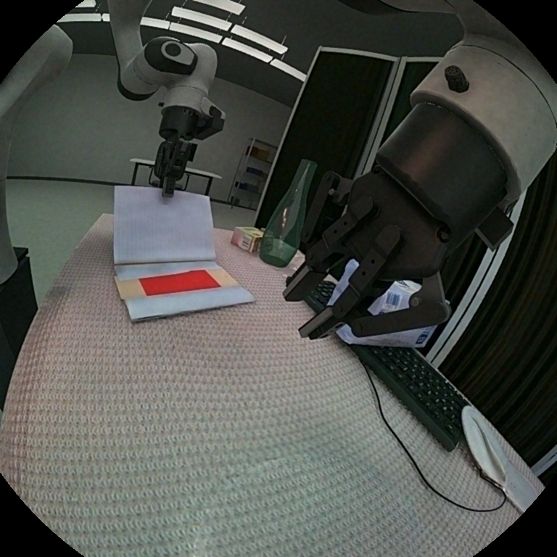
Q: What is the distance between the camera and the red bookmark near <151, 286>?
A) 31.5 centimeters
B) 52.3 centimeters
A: A)
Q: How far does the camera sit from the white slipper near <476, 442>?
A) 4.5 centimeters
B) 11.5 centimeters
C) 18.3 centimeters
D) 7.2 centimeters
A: C)
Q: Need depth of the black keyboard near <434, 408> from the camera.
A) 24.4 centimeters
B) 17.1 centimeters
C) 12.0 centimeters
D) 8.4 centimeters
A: A)
